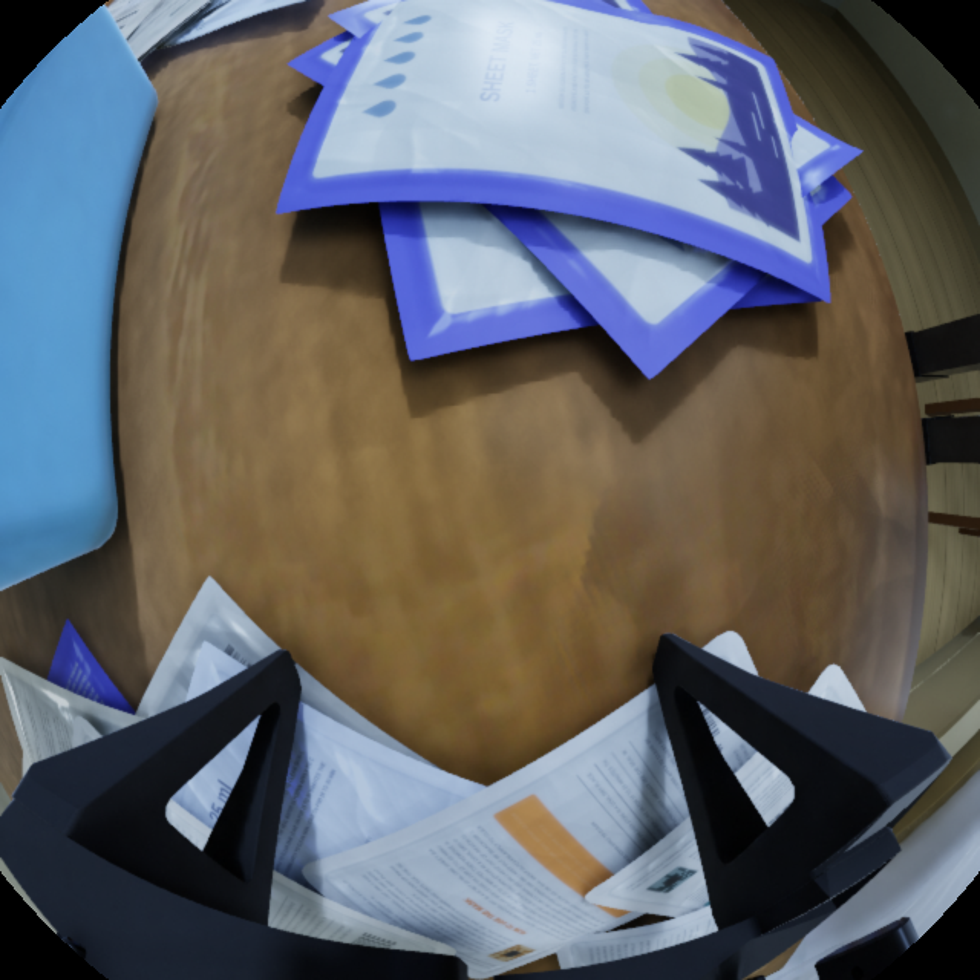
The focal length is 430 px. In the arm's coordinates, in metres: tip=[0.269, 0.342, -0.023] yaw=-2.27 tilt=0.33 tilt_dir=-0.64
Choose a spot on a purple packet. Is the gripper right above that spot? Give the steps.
Purple packet: pixel (812, 143)
Going straight down, the gripper lands at: (474, 663)
Error right in the image: about 0.126 m
Error up in the image: about 0.165 m
Image right, in the arm's axes = (cos(yaw), sin(yaw)) = (cos(-2.27), sin(-2.27)) = (-0.644, -0.765)
Image up, in the arm's axes = (-sin(yaw), cos(yaw)) = (0.765, -0.644)
Move = error right * image right + error up * image up = 0.126 * (-0.644, -0.765) + 0.165 * (0.765, -0.644) = (0.045, -0.203) m
Goal = tip + move = (0.269, 0.342) + (0.045, -0.203) = (0.314, 0.139) m
Distance to move = sqrt(0.045^2 + (-0.203)^2) = 0.208 m
Lined up (within 0.02 m)? 0.208 >= 0.02, so no
